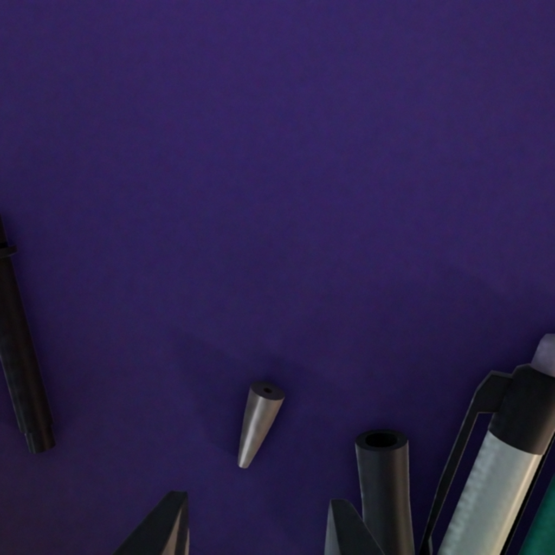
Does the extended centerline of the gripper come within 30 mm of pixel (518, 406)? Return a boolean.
false
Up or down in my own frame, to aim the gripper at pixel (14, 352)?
up
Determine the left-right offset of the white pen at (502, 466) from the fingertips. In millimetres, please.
right by 48 mm
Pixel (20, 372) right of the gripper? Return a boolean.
false
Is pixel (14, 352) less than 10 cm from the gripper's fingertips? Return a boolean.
true
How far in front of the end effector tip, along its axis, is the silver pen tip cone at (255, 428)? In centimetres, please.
3.1 cm
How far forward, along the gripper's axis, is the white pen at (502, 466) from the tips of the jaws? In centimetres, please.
2.5 cm
